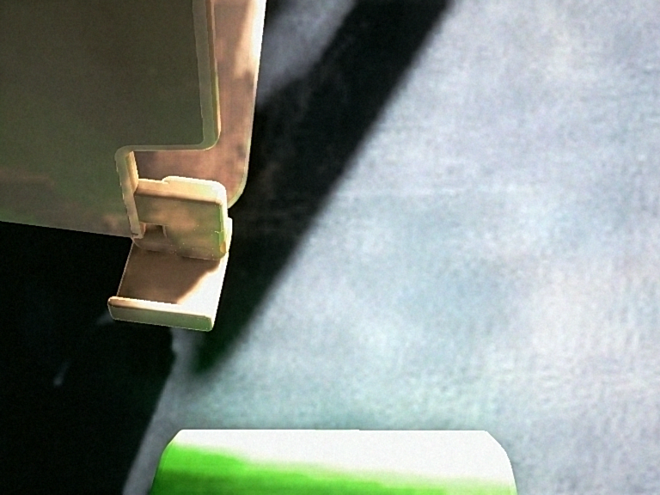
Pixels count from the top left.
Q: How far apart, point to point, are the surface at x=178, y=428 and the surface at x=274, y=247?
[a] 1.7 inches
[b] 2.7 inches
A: [a]
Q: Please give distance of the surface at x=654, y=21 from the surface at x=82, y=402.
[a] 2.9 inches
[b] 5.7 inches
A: [b]
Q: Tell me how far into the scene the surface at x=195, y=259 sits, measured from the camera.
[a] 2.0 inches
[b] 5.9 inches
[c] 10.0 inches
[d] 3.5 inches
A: [b]
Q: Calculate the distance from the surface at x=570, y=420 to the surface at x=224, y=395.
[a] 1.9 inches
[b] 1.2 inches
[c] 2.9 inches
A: [c]
